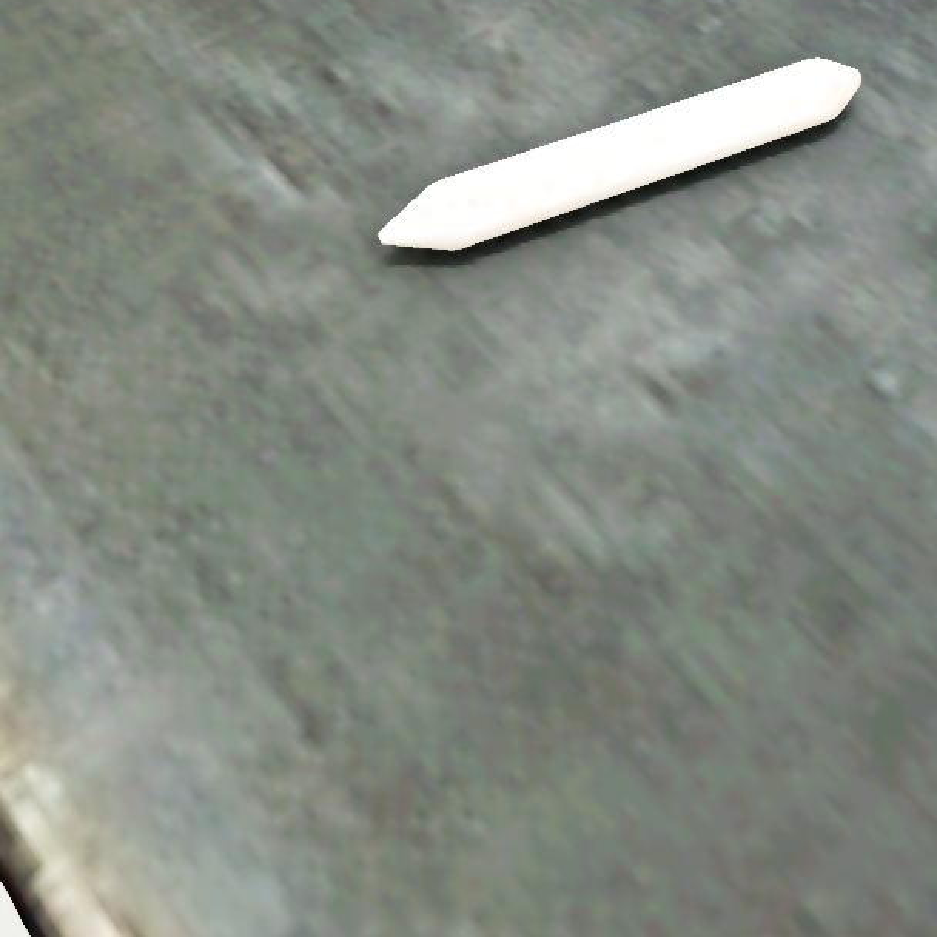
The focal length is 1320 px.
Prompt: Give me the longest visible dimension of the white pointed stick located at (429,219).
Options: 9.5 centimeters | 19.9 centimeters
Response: 9.5 centimeters

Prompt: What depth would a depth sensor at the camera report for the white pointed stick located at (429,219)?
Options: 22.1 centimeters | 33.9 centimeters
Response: 22.1 centimeters

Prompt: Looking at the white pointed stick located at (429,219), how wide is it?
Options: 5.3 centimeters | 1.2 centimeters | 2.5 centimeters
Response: 1.2 centimeters

